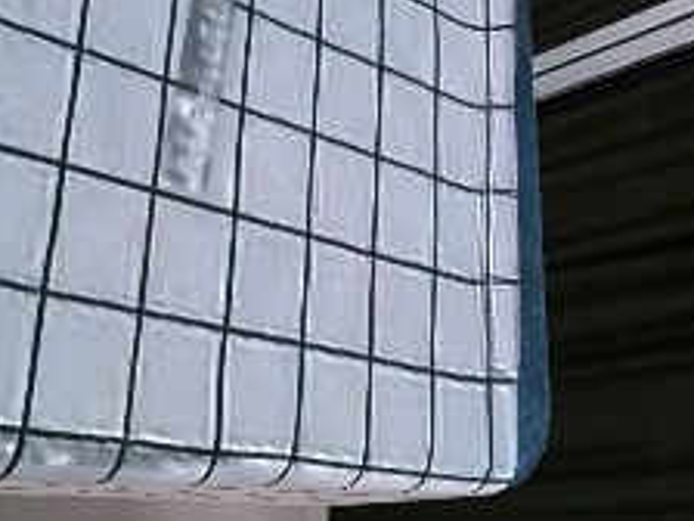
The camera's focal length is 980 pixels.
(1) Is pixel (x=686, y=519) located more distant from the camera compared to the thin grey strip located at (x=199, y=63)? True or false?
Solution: true
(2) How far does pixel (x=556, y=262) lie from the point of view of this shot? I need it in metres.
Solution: around 0.853 m
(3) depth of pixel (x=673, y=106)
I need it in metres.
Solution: around 0.789 m
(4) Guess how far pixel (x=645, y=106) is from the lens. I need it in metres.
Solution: around 0.808 m
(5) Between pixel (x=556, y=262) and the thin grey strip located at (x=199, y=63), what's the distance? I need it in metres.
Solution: around 0.518 m
